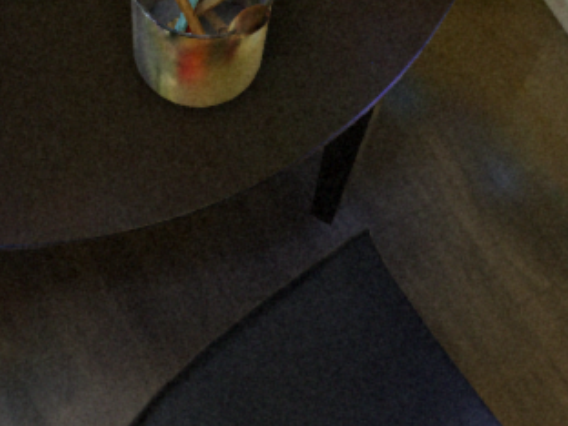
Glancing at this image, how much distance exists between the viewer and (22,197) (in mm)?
1141

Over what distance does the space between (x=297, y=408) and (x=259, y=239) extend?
0.58 m

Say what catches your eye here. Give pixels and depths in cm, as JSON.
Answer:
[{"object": "black chair", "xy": [319, 403], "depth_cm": 139.4}, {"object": "brown wooden spoon", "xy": [252, 19], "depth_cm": 102.2}]

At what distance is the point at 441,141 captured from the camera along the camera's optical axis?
2.02 meters

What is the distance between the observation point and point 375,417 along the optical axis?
4.585ft

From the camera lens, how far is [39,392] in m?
1.82

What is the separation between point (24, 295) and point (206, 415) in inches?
23.14

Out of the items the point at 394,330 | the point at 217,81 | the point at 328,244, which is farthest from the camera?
the point at 328,244

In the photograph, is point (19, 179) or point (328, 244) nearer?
point (19, 179)

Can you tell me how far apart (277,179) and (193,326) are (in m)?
0.28

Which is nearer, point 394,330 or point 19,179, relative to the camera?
point 19,179

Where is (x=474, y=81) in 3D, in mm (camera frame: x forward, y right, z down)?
(2065, 315, -220)

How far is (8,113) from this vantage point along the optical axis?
3.819ft

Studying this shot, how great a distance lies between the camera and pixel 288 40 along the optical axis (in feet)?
4.01

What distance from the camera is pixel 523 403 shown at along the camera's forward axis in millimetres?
1911

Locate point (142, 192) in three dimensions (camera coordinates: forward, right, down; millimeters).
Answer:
(1157, -133, -20)

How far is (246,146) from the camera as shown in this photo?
1.18 m

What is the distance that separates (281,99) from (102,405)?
0.79 metres
